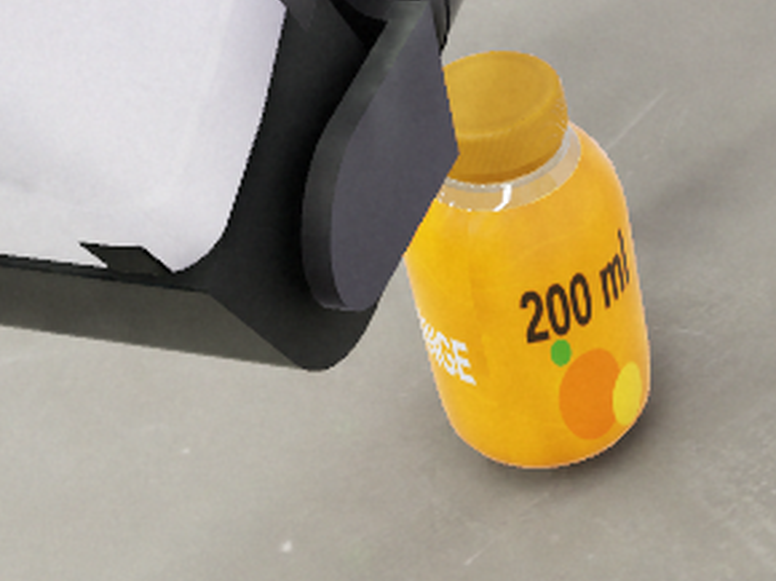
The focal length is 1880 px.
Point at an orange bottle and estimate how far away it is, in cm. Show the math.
Pixel: (504, 373)
Edge pixels: (423, 330), (636, 275)
Size in pixels = sqrt((636 - 423)**2 + (330 - 275)**2) = 220 px
Actual size ~ 6.0 cm
Depth = focal length * actual size / size in pixels = 1880 * 6.0 / 220 = 51.3 cm
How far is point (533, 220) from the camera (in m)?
0.481
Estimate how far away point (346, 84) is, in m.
0.324
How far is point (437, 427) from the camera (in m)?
0.559
